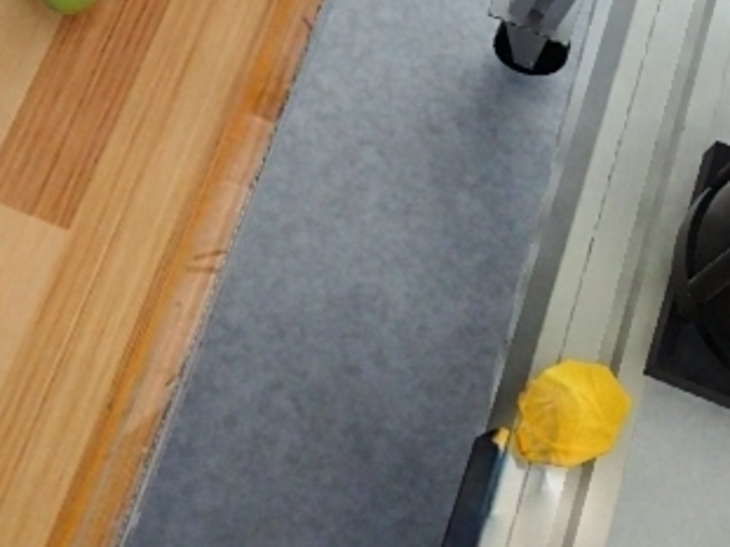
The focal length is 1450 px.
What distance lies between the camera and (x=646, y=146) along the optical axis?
526 millimetres

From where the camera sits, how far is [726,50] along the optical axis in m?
0.55

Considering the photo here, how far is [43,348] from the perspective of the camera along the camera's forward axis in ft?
1.46

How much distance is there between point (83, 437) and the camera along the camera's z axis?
439 mm

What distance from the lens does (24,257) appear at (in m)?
0.46

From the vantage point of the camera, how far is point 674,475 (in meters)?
0.53

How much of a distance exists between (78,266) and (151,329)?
3.1cm

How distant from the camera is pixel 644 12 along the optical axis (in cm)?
54.6

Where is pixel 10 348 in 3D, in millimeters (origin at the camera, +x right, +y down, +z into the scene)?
(-110, 23, 444)

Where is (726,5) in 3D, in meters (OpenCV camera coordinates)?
(0.135, -0.100, 0.555)

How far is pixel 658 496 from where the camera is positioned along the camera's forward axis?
0.52 m

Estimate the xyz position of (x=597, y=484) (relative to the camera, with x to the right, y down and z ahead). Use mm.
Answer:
(75, 68, 476)

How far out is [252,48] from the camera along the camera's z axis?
50.0 centimetres

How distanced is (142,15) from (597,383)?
0.645ft
